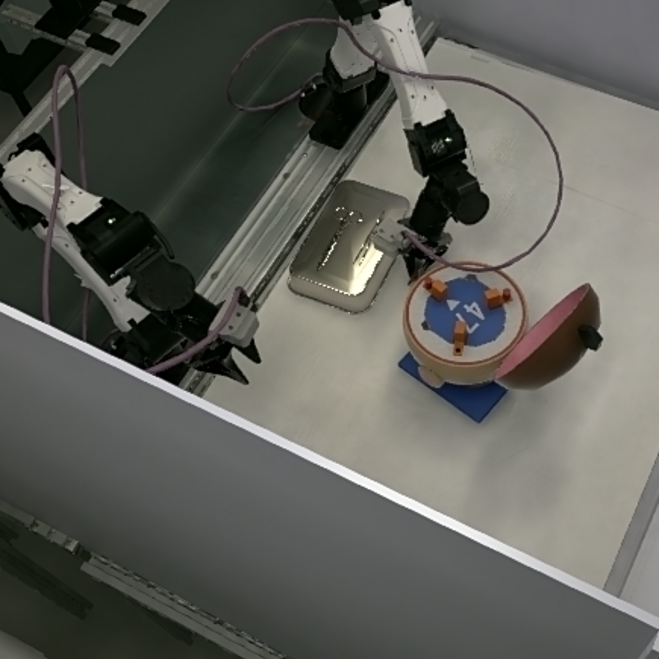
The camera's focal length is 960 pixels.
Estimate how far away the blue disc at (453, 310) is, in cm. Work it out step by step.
True size ≈ 12.0 cm
Edges: (425, 306), (504, 318)
Apparent size = √((504 − 425)² + (318 − 306)²) = 80 px
Depth = focal length × true size ÷ apparent size = 960 × 12.0 ÷ 80 = 144.0 cm
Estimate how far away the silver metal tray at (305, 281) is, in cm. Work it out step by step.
True size ≈ 23.2 cm
Edges: (322, 304), (379, 189)
Apparent size = √((379 − 322)² + (304 − 189)²) = 128 px
Depth = focal length × true size ÷ apparent size = 960 × 23.2 ÷ 128 = 174.0 cm
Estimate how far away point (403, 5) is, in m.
1.398
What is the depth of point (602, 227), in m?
1.694
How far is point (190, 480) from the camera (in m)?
0.689
